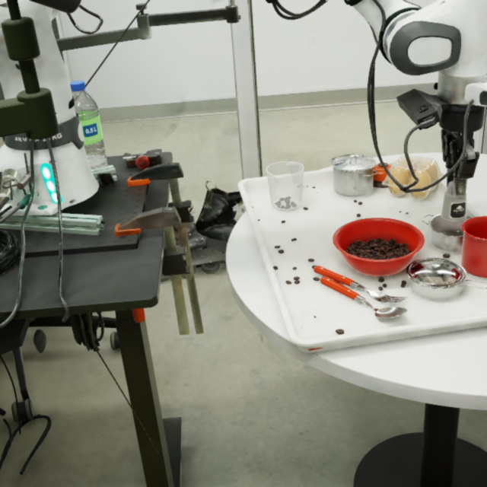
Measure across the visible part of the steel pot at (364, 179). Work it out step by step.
Physical size ≈ 8.8 cm
Edges: (333, 180), (372, 182)
Size in pixels = √((372 − 333)² + (182 − 180)²) = 39 px
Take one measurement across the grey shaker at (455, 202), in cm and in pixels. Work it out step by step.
Physical size ≈ 4.1 cm
Edges: (443, 200), (466, 204)
Size in pixels = √((466 − 443)² + (204 − 200)²) = 23 px
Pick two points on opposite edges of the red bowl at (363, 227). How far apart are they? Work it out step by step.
Physical size ≈ 15.1 cm
Edges: (335, 246), (422, 246)
Size in pixels = 422 − 335 = 87 px
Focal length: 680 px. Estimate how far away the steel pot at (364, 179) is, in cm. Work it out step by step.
Depth = focal length × physical size ÷ size in pixels = 680 × 8.8 ÷ 39 = 153.4 cm
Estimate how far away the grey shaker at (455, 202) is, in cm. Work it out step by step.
Depth = focal length × physical size ÷ size in pixels = 680 × 4.1 ÷ 23 = 121.2 cm
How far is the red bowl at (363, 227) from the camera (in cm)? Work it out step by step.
Depth = focal length × physical size ÷ size in pixels = 680 × 15.1 ÷ 87 = 118.0 cm
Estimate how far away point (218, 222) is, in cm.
274.6
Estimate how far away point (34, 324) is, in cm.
228.5
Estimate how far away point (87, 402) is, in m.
2.061
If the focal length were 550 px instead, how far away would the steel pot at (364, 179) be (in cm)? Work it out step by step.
Depth = focal length × physical size ÷ size in pixels = 550 × 8.8 ÷ 39 = 124.1 cm
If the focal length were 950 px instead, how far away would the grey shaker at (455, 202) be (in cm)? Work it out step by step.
Depth = focal length × physical size ÷ size in pixels = 950 × 4.1 ÷ 23 = 169.3 cm
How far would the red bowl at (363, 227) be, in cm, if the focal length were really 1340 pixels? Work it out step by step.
Depth = focal length × physical size ÷ size in pixels = 1340 × 15.1 ÷ 87 = 232.6 cm
